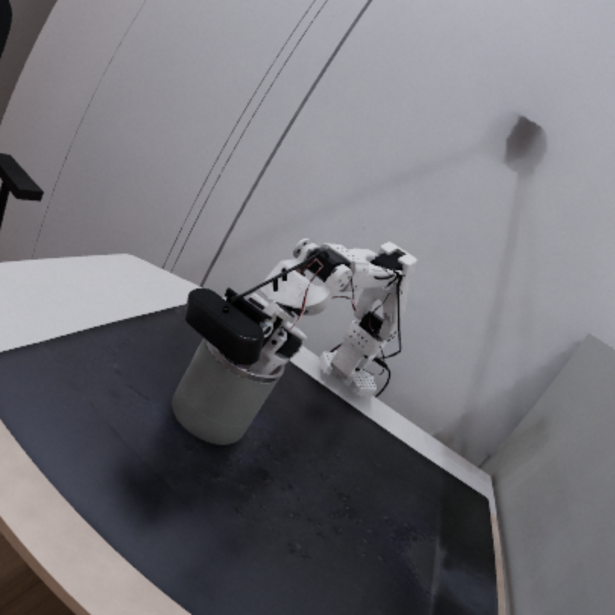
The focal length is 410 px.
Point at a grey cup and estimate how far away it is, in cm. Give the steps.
Pixel: (204, 406)
Edges: (185, 372), (258, 410)
Size in the image = √((258 − 185)² + (410 − 372)²) = 82 px
Real size ≈ 8.4 cm
Depth = focal length × real size ÷ size in the image = 410 × 8.4 ÷ 82 = 42.0 cm
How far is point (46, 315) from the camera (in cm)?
41.6
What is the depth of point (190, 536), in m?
0.286
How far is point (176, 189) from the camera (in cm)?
90.0
